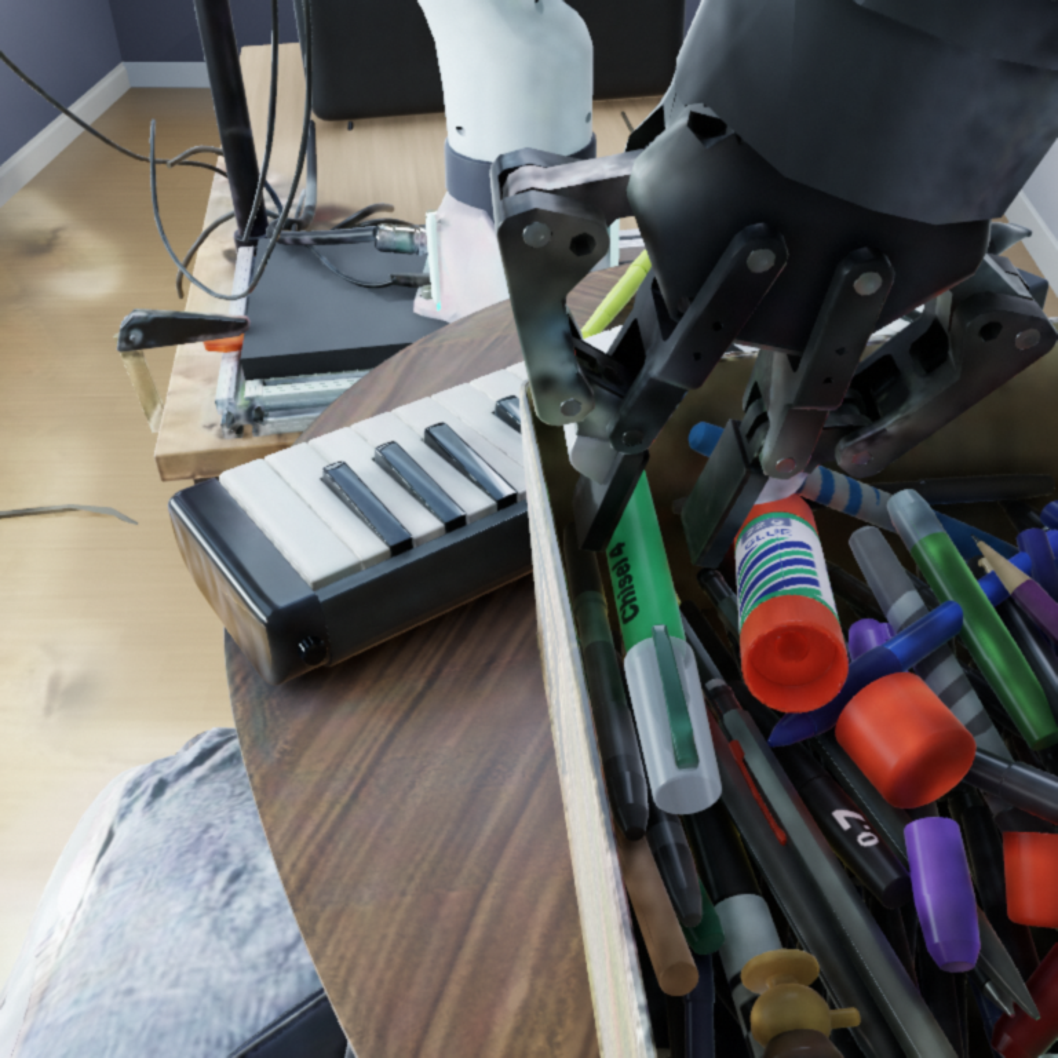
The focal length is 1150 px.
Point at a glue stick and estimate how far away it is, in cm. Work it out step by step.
Location: (785, 646)
Endpoints: (738, 616), (833, 595)
Span in the image = sqrt((833 - 738)**2 + (616 - 595)**2) = 97 px
True span ~ 2.6 cm
Depth = focal length * true span / span in the image = 1150 * 2.6 / 97 = 30.8 cm
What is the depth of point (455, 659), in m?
0.413
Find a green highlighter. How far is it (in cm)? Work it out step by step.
Location: (637, 584)
Endpoints: (625, 651), (685, 637)
Span in the image = sqrt((685 - 625)**2 + (651 - 637)**2) = 62 px
True span ~ 1.6 cm
Depth = focal length * true span / span in the image = 1150 * 1.6 / 62 = 29.7 cm
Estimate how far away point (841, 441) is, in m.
0.291
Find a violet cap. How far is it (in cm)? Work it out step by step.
Location: (933, 887)
Endpoints: (931, 817), (957, 972)
Span in the image = sqrt((957 - 931)**2 + (972 - 817)**2) = 157 px
True span ~ 3.3 cm
Depth = focal length * true span / span in the image = 1150 * 3.3 / 157 = 24.2 cm
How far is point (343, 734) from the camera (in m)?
0.386
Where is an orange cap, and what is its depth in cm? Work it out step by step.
Location: (891, 745)
Endpoints: (859, 690), (949, 790)
Span in the image = sqrt((949 - 859)**2 + (790 - 690)**2) = 135 px
True span ~ 3.3 cm
Depth = focal length * true span / span in the image = 1150 * 3.3 / 135 = 28.1 cm
